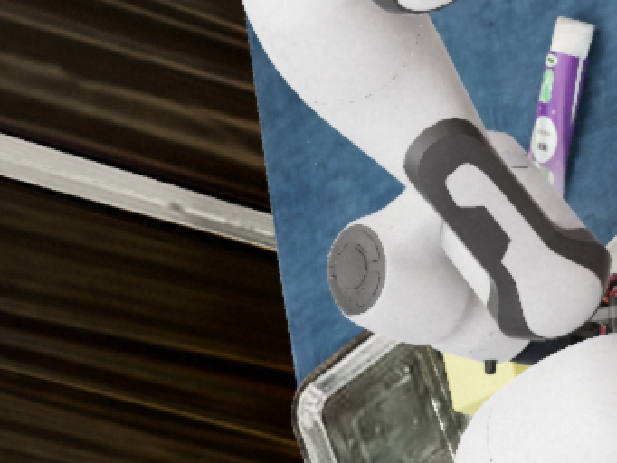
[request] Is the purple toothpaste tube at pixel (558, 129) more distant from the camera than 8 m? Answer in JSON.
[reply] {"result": false}
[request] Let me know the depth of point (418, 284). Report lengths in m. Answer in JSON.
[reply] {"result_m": 3.18}
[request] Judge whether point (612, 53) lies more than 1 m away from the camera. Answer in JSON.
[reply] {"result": true}
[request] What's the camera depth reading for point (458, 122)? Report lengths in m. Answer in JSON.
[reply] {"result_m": 3.00}
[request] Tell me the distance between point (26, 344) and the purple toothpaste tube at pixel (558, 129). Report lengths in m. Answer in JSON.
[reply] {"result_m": 0.53}
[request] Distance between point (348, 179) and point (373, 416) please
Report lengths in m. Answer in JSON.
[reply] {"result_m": 0.22}
